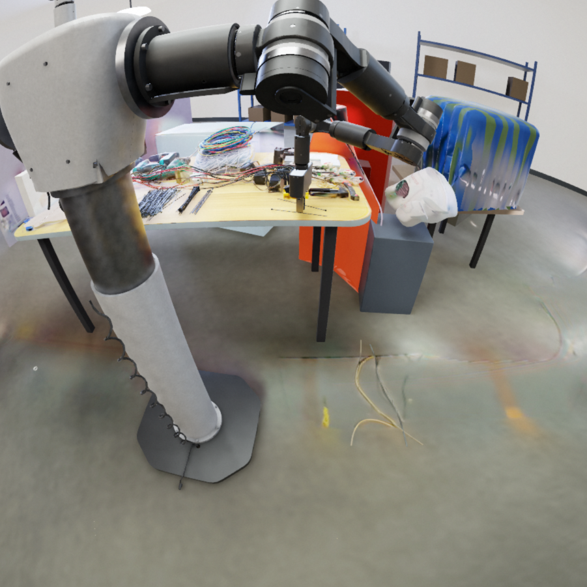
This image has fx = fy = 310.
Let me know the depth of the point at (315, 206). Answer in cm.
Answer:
105.0
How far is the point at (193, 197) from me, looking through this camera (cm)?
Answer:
111.5
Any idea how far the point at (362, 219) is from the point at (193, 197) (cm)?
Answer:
64.8
